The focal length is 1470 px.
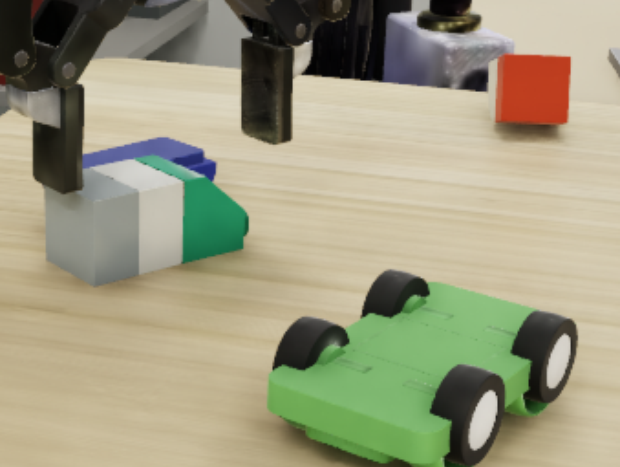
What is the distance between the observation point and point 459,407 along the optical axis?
0.38m

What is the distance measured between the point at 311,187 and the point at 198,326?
0.515 feet

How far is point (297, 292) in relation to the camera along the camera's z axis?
517 millimetres

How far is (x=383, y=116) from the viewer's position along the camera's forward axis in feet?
2.43

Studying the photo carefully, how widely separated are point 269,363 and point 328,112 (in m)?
0.30

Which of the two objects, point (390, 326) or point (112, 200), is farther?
point (112, 200)

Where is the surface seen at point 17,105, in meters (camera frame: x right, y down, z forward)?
(-0.097, -0.043, 0.484)

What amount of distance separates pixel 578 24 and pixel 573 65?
7.16 inches

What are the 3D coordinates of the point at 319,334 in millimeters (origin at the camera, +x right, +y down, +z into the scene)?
(3, 28, 407)

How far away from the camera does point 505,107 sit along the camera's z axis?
2.337ft

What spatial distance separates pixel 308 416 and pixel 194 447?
3.6 centimetres

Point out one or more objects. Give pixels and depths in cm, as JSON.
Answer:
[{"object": "green toy car", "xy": [414, 372], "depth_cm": 40.7}]

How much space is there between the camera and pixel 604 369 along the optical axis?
470 mm

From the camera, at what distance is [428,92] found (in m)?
0.79

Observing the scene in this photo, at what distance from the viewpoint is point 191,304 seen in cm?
50.1

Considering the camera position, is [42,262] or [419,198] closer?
[42,262]

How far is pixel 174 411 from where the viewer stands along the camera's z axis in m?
0.43

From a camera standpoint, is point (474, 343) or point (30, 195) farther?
point (30, 195)
